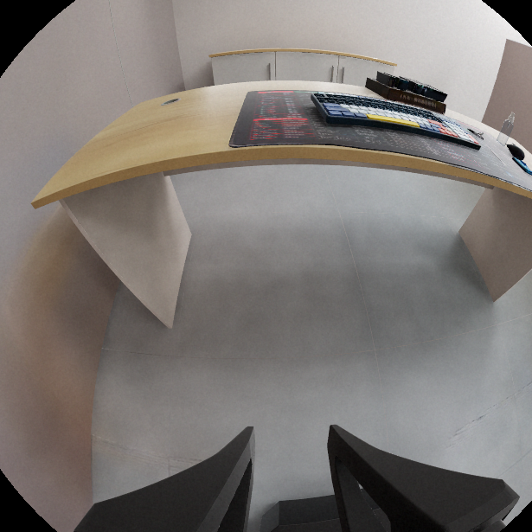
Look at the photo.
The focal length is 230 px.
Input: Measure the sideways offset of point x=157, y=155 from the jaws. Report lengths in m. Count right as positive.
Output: -0.19
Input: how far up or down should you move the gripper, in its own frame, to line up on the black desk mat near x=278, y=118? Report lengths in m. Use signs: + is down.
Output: -0.33
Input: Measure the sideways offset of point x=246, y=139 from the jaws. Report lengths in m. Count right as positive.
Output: -0.05
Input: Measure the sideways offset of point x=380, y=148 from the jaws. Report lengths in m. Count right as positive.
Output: +0.14
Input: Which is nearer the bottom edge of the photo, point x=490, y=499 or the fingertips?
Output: point x=490, y=499
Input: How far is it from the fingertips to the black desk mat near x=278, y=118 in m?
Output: 0.43
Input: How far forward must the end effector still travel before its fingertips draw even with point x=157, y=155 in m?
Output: 0.22
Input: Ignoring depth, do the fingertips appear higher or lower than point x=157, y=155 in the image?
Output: lower
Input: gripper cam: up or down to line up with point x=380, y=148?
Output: up
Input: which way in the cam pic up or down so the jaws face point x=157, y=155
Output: up
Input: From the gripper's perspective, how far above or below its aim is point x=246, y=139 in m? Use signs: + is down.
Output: -0.26
